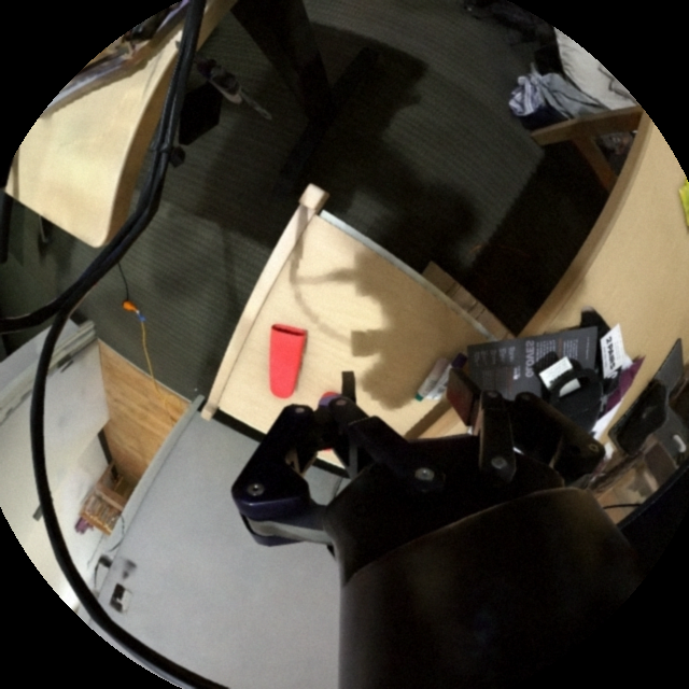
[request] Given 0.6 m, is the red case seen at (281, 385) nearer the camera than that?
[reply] yep
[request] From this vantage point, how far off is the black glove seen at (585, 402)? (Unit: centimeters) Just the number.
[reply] 19
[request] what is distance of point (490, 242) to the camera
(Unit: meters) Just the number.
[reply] 0.86
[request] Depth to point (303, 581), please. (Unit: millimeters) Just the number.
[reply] 801
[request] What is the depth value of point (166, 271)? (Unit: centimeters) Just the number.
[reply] 98
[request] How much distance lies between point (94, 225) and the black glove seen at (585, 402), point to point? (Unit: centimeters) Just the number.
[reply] 50
